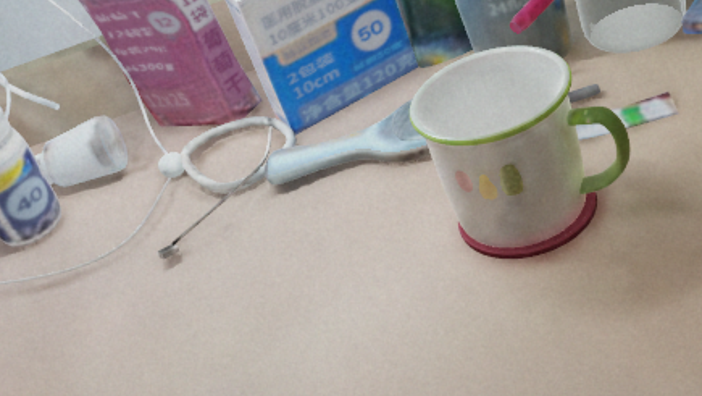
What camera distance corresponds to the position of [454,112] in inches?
28.16

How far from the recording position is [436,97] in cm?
70.2

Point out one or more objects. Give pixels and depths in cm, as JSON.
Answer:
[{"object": "white mug", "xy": [472, 125], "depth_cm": 72.7}, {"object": "red coaster", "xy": [557, 240], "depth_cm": 68.7}, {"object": "pink carton", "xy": [184, 62], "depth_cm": 90.7}]

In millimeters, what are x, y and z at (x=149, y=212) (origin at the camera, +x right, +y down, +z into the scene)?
(-157, 11, 861)

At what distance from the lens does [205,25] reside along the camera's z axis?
893mm

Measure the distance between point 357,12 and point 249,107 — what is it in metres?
0.14

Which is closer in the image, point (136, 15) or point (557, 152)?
point (557, 152)

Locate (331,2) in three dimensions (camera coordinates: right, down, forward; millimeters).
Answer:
(-15, -150, 857)

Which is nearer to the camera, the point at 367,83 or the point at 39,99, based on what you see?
the point at 367,83

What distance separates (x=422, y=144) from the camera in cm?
80.5

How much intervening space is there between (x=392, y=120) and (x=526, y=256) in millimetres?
190

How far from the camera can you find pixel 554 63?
2.219 feet

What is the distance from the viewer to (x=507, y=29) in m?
0.83

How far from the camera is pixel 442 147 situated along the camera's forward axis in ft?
2.16

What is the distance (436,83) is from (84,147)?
346mm

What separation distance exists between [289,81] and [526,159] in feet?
0.91

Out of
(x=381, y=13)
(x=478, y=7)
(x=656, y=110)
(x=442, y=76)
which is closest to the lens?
(x=442, y=76)

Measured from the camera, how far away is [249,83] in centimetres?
94.2
